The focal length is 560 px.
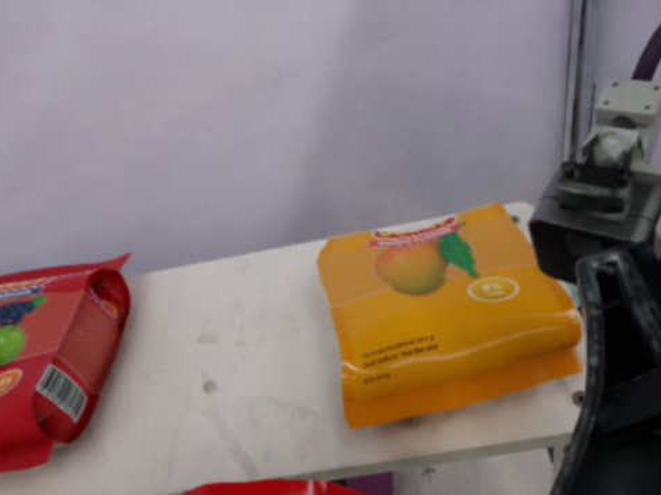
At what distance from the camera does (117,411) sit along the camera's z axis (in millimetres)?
397

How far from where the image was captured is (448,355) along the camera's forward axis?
30.4 centimetres

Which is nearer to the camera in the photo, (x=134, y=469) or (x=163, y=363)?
(x=134, y=469)

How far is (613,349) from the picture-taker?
0.458 ft

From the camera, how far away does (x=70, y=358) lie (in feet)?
1.242

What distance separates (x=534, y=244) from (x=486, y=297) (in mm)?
112

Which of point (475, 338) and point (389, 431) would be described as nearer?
point (475, 338)

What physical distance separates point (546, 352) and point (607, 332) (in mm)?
171

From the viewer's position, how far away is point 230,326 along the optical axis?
42.7cm

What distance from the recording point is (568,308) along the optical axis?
29.7 centimetres

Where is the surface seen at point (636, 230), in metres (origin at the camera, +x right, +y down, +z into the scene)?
(0.098, -0.005, 0.173)

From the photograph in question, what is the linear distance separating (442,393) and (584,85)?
0.582 metres

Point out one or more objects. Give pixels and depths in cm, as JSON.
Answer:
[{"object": "orange candy bag", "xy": [473, 297], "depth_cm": 31.4}]

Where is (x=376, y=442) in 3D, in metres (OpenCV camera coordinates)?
(0.028, 0.117, 0.333)

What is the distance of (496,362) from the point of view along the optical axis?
0.997 feet

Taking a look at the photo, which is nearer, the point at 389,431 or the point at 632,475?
the point at 632,475

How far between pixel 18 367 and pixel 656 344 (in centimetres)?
37.4

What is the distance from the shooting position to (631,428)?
0.116 metres
